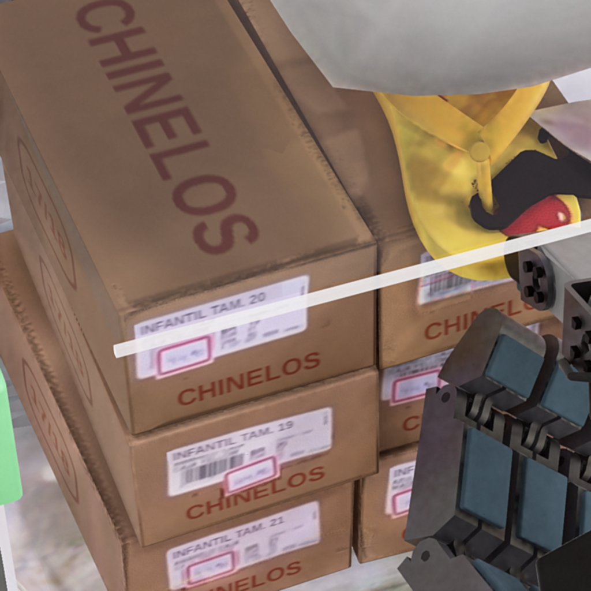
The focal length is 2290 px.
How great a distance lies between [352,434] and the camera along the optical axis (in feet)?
2.814

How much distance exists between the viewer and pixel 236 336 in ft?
2.625

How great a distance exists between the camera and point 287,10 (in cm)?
64.8

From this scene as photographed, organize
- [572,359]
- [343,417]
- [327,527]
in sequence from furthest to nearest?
[327,527], [343,417], [572,359]

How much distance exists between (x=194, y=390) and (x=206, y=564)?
0.109m

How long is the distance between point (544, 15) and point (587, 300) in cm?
10.6

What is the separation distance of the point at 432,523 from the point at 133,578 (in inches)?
6.02

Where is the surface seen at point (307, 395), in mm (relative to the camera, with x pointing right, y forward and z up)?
(4, 831, -36)

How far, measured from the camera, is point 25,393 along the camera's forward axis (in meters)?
0.979

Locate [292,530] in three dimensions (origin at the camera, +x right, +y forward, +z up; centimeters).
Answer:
(-0.1, 89.9, -9.2)

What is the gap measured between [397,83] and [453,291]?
7.91 inches

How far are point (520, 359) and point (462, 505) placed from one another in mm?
59

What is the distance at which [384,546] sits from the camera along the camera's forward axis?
0.930 metres

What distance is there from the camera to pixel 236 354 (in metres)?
0.806

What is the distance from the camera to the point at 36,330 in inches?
37.07

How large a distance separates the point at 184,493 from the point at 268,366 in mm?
64

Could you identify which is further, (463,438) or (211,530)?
(211,530)

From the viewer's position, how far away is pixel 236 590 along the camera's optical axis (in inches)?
35.94

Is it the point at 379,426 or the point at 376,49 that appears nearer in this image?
the point at 376,49

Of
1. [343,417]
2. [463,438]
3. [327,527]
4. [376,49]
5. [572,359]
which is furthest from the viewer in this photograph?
[327,527]

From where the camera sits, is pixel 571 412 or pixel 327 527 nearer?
pixel 571 412

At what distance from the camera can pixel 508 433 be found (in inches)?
32.10

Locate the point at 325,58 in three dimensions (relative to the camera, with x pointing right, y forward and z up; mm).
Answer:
(8, 645, 67)
